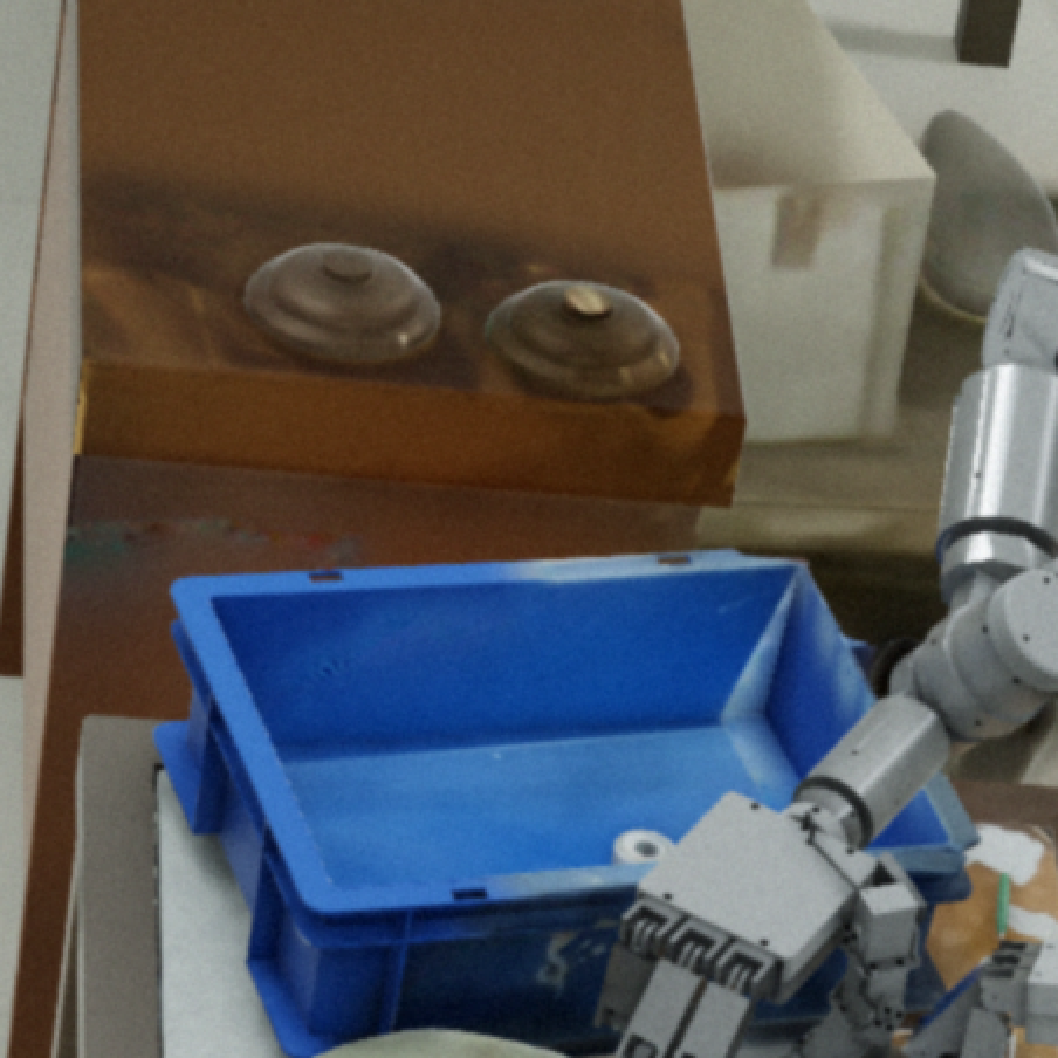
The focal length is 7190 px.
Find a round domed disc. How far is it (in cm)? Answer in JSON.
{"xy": [586, 326], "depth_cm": 475.8}
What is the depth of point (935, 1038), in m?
3.806
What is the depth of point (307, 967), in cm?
395.5
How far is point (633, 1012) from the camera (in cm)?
380.3
